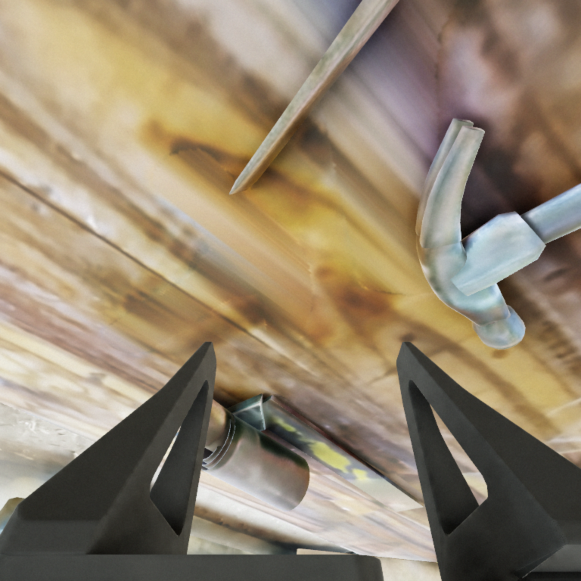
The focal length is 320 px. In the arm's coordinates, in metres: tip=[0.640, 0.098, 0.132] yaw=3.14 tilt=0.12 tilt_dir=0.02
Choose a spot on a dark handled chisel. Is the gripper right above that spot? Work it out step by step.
Dark handled chisel: pixel (332, 67)
Where the gripper would land: (317, 248)
Gap right in the picture ≈ 0.002 m
Gap up in the picture ≈ 0.094 m
Picture right, in the arm's axes = (cos(yaw), sin(yaw)) = (cos(3.14), sin(3.14)) = (-1.000, 0.002)
Picture up, in the arm's axes = (-sin(yaw), cos(yaw)) = (-0.002, -1.000)
Move = gap right × picture right + gap up × picture up = 0.002 × (-1.000, 0.002) + 0.094 × (-0.002, -1.000) = (-0.002, -0.094) m
New position = tip + move = (0.640, 0.098) + (-0.002, -0.094) = (0.638, 0.004) m
Length of the move = √((-0.002)² + (-0.094)²) = 0.094 m
Lined up (within 0.02 m)? 0.094 ≥ 0.02, so no
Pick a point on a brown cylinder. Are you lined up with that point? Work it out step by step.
Brown cylinder: pixel (228, 435)
Where the gripper would land: (317, 248)
Gap right in the picture ≈ -0.069 m
Gap up in the picture ≈ -0.178 m
Picture right, in the arm's axes = (cos(yaw), sin(yaw)) = (cos(3.14), sin(3.14)) = (-1.000, 0.002)
Picture up, in the arm's axes = (-sin(yaw), cos(yaw)) = (-0.002, -1.000)
Move = gap right × picture right + gap up × picture up = -0.069 × (-1.000, 0.002) + (-0.178) × (-0.002, -1.000) = (0.069, 0.178) m
New position = tip + move = (0.640, 0.098) + (0.069, 0.178) = (0.709, 0.276) m
Length of the move = √(0.069² + 0.178²) = 0.191 m
Lined up (within 0.02 m)? 0.191 ≥ 0.02, so no
